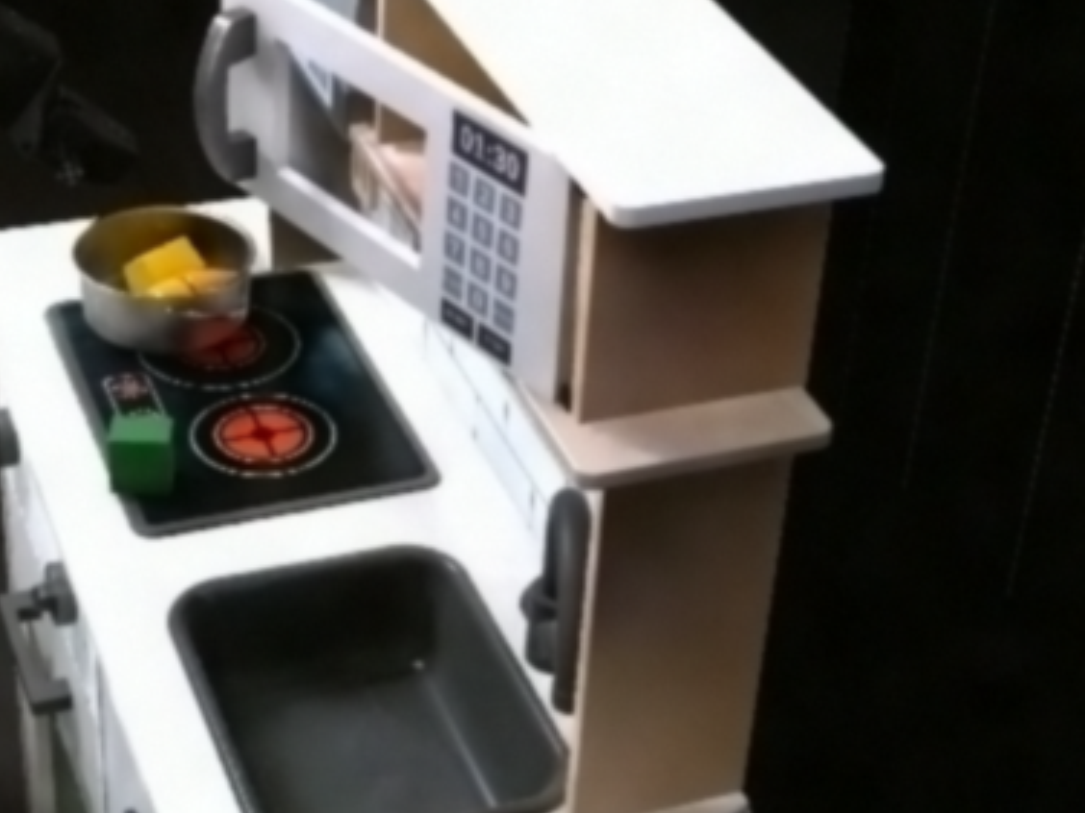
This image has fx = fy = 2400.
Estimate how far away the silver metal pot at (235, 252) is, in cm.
157.6
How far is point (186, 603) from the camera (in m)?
1.376
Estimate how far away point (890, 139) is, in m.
2.368
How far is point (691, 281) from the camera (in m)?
1.069
